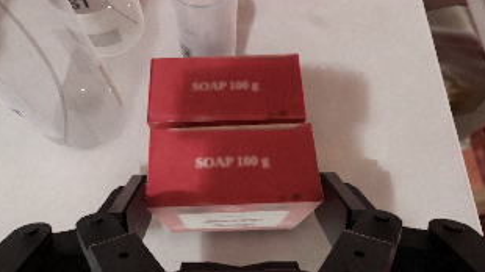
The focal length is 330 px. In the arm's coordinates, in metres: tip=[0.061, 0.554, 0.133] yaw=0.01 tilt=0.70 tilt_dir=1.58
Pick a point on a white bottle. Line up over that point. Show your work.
White bottle: at (202, 2)
Spot straight below the gripper: (230, 211)
Offset right in the picture ≈ -0.011 m
Offset up in the picture ≈ 0.074 m
Picture right, in the arm's axes = (cos(yaw), sin(yaw)) = (cos(0.01), sin(0.01)) = (1.000, 0.010)
Picture up, in the arm's axes = (-sin(yaw), cos(yaw)) = (-0.010, 1.000)
Move = offset right · picture right + offset up · picture up = -0.011 · (1.000, 0.010) + 0.074 · (-0.010, 1.000) = (-0.012, 0.074) m
New position = tip + move = (0.061, 0.554) + (-0.012, 0.074) = (0.049, 0.628) m
Length of the move = √((-0.012)² + 0.074²) = 0.075 m
Lined up already (within 0.02 m)? 0.075 ≥ 0.02, so no
